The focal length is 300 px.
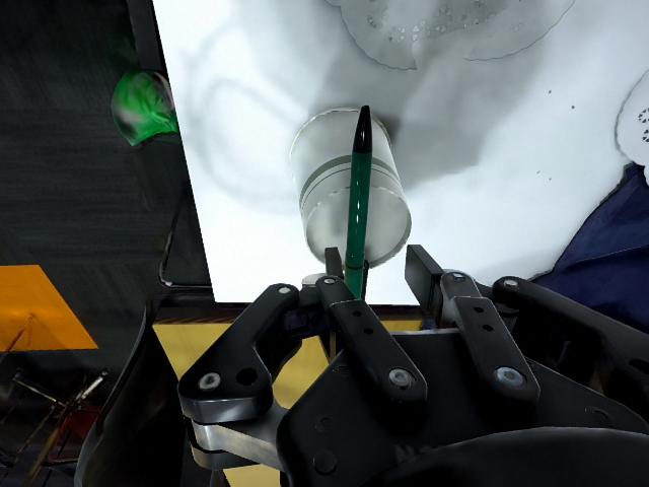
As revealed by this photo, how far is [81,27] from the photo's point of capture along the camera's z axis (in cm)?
75.3

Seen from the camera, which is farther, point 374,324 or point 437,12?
point 437,12

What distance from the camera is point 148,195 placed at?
1050 mm

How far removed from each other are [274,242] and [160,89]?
2.525 ft

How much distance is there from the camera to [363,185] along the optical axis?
150 mm

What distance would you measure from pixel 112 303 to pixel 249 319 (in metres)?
1.614

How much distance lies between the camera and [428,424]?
0.227 feet

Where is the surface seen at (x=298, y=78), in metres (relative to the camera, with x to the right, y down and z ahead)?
(-0.020, -0.123, 0.226)

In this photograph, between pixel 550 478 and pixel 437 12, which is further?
pixel 437 12

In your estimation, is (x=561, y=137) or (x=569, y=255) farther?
(x=569, y=255)

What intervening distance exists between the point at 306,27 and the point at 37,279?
164.3cm

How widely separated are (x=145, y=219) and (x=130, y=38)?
58.4 cm

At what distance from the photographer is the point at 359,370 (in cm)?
8.4

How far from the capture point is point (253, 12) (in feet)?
0.657

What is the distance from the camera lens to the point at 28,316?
1383 millimetres

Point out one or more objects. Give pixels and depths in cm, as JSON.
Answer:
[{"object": "green pen", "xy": [363, 162], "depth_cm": 14.4}]

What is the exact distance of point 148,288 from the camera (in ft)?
4.340

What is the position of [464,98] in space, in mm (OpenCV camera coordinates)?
(109, -113, 244)
